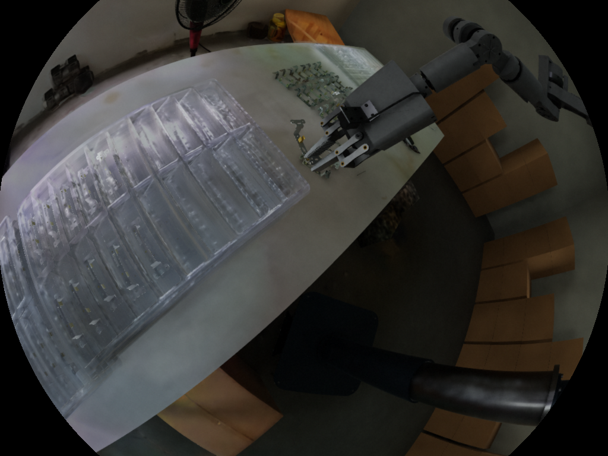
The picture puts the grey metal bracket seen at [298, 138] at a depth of 38 cm.
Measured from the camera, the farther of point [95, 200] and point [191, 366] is point [191, 366].
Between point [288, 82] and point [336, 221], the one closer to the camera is point [336, 221].
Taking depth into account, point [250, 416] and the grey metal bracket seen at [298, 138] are 90 cm apart.
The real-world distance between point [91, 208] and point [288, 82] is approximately 76 cm.
